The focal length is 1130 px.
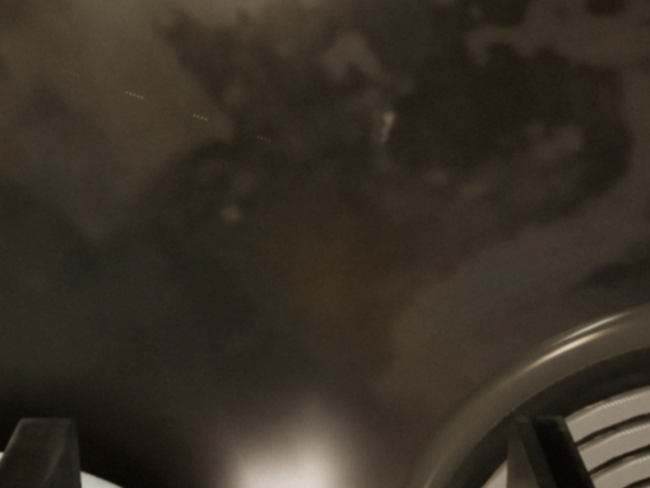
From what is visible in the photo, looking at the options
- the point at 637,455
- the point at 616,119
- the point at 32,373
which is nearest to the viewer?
the point at 616,119

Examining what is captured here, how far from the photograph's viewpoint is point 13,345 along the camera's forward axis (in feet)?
1.242

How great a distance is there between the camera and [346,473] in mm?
386

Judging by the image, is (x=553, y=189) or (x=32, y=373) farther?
(x=32, y=373)

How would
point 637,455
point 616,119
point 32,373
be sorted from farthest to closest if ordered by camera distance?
point 32,373 > point 637,455 > point 616,119

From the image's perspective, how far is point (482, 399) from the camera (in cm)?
36.1

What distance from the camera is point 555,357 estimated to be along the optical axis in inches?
13.79

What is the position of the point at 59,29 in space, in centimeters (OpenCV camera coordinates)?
(-7.6, -6.1, 32.4)

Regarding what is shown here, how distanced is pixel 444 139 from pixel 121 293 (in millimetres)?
116

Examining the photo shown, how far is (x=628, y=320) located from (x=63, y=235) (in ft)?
0.580

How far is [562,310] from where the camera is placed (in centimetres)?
34.6

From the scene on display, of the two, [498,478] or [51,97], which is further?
[498,478]

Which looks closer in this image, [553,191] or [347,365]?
[553,191]

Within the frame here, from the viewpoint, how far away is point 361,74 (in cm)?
31.9

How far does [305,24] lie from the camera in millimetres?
314

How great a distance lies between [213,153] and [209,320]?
5.9cm

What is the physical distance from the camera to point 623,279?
33.9 cm

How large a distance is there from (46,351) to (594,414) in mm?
179

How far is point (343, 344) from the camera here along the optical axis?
1.188 ft

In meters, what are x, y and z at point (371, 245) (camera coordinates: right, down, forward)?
(0.014, 0.000, 0.344)

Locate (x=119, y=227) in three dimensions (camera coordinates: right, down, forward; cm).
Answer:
(-6.4, -0.5, 35.2)

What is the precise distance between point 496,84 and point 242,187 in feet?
0.268

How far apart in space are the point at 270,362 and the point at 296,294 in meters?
0.028
